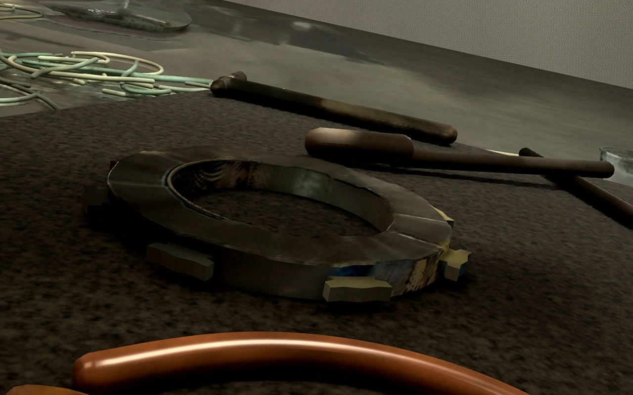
Looking at this photo, what's the depth of the bar at pixel (234, 87)?
Answer: It's roughly 447 mm from the lens.
What's the z-distance of point (577, 375) from the camera?
Answer: Estimated at 179 mm.
Work out how far the circular metal ring at pixel (158, 213) is from the camera's viewpoint.
Answer: About 204 mm.
